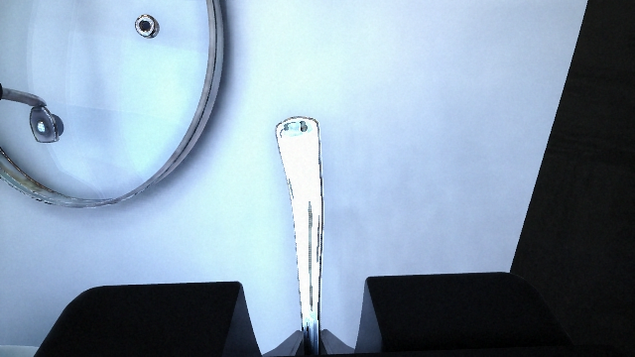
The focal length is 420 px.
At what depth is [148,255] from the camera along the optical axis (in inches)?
8.87

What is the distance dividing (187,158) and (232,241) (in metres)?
0.048

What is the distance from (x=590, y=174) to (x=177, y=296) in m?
0.825

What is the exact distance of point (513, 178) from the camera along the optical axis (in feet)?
0.571

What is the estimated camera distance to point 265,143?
0.201 meters

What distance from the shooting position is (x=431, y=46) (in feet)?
0.582

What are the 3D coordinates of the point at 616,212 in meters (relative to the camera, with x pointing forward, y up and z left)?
(0.712, -0.058, -0.507)

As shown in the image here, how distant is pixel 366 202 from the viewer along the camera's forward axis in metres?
0.191

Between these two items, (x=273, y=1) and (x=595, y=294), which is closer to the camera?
(x=273, y=1)

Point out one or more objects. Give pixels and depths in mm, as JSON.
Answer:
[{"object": "silver spoon", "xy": [294, 157], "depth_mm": 154}]

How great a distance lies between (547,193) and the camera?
737 millimetres

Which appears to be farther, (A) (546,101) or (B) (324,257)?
(B) (324,257)

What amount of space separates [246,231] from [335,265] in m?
0.047

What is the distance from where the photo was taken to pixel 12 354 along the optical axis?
19.1 cm

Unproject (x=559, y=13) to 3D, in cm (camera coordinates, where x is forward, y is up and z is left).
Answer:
(16.4, 6.4, -9.4)

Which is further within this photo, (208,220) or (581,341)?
(581,341)

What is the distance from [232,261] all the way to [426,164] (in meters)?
0.106

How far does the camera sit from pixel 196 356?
4.0 cm
